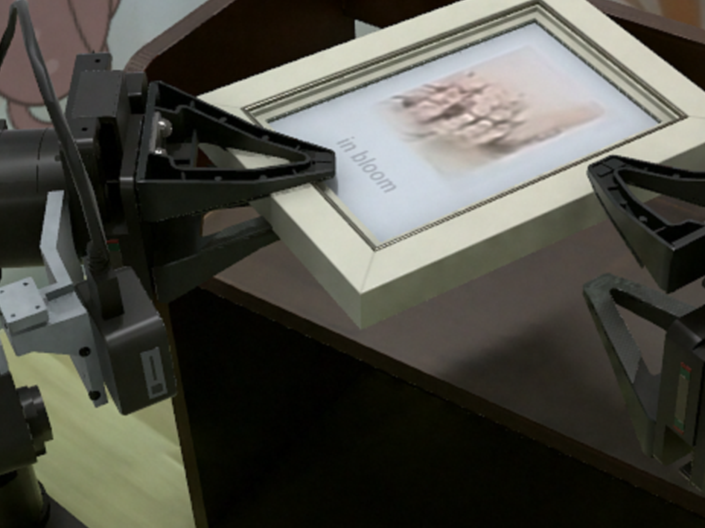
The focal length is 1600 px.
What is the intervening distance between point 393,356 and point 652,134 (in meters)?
0.231

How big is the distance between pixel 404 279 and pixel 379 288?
0.011 m

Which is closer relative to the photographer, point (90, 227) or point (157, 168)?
point (90, 227)

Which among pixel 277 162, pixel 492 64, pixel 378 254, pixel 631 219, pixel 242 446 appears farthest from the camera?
pixel 242 446

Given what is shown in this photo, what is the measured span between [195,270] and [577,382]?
0.255 meters

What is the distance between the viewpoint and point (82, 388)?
1.216 metres

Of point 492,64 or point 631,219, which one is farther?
point 492,64

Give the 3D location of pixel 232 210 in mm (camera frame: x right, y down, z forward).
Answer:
(-71, -32, 951)

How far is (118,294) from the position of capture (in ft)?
1.930

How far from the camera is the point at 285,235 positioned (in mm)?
648

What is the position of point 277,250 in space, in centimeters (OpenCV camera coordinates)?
(-4.3, -0.8, 92.1)

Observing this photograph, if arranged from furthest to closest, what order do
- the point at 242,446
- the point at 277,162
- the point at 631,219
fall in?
the point at 242,446
the point at 277,162
the point at 631,219

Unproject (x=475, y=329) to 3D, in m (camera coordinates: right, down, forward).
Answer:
(0.066, 0.035, 0.861)

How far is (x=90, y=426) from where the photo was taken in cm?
118.5

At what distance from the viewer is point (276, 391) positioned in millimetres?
1095

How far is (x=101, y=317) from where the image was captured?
1.952ft

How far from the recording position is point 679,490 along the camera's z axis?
0.769 m

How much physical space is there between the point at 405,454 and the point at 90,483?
8.86 inches

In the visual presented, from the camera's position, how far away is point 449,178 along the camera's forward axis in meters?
0.663

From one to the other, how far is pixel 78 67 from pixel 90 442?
57.4 centimetres

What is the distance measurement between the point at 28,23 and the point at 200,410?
0.483 metres

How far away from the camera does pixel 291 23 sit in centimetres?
95.5

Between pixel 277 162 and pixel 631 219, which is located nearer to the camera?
pixel 631 219
